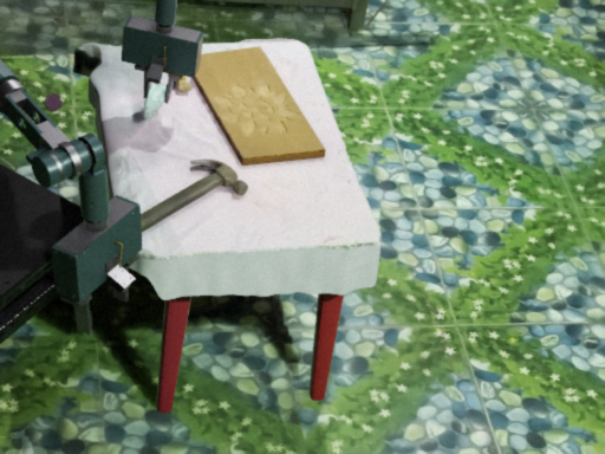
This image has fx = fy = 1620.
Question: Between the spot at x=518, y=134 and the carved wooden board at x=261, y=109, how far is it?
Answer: 1.09 m

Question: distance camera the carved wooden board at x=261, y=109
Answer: 3.31 m

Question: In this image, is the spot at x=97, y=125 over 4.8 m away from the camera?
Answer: no

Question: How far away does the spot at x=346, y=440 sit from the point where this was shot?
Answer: 3.30 m

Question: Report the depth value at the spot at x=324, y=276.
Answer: 3.09 m

